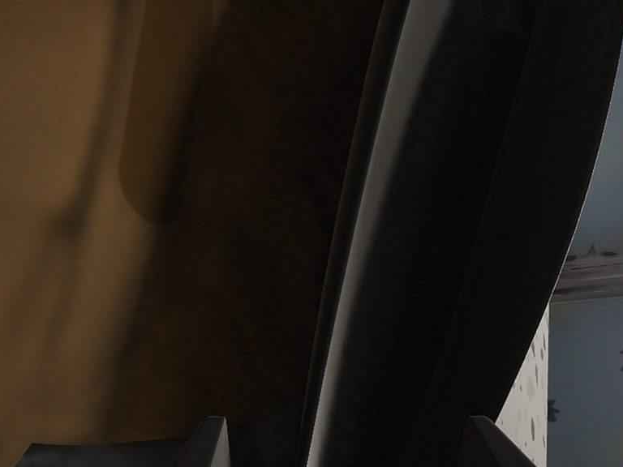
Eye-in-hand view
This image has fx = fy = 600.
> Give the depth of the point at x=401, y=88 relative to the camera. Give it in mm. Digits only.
136
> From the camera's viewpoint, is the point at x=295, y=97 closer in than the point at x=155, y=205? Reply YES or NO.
NO.
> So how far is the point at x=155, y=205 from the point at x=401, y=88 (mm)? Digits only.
65
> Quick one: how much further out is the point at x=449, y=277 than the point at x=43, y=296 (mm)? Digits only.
111
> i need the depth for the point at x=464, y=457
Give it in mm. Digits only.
92
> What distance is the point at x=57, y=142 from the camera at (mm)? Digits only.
83
